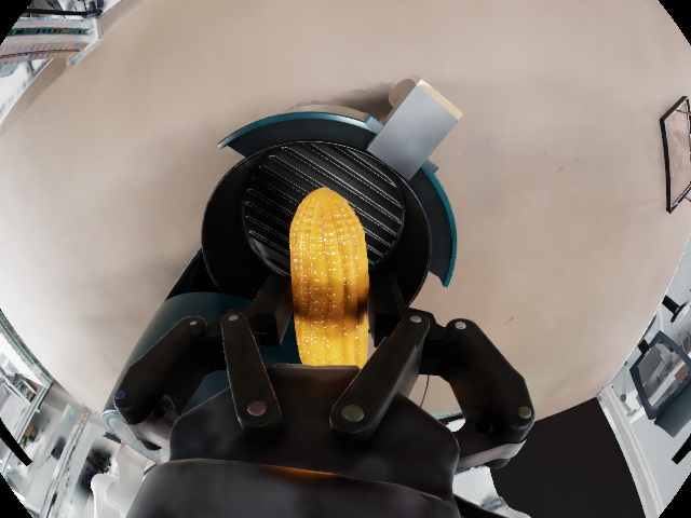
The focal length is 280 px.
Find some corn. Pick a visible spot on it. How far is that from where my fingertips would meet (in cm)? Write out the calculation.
Where the fingertips would meet: pixel (331, 286), depth: about 17.6 cm
Corn: pixel (327, 222), depth: about 12.3 cm
Forward = object depth - fingertip depth = 12.3 - 17.6 = -5.3 cm
Right of the fingertips: about 0.1 cm
Down from the fingertips: about -3.4 cm
Total distance = sqrt(forward^2 + right^2 + down^2) = sqrt((-5.3)^2 + 0.1^2 + (-3.4)^2) = 6.3 cm
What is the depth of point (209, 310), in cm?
20.2
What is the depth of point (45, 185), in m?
0.284
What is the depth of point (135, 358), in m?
0.165
